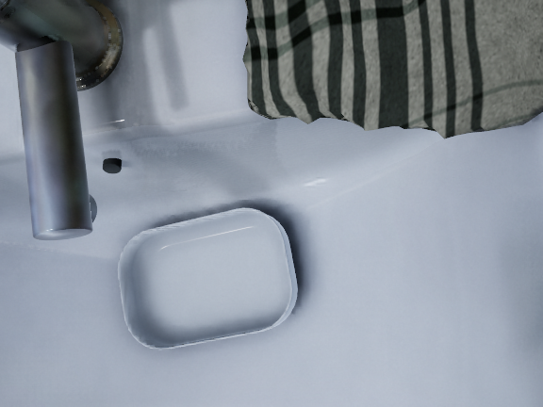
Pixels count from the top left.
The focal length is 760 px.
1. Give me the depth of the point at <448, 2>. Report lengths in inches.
The depth is 15.0 inches.
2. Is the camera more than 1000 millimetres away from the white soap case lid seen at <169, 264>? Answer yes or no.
No.
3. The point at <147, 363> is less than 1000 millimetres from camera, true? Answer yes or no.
Yes.
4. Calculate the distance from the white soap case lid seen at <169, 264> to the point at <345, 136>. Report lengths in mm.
Somewhere around 165 millimetres.
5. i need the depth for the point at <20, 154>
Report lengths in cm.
The depth is 43.7 centimetres.
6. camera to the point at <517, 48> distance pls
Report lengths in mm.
About 370 millimetres from the camera.
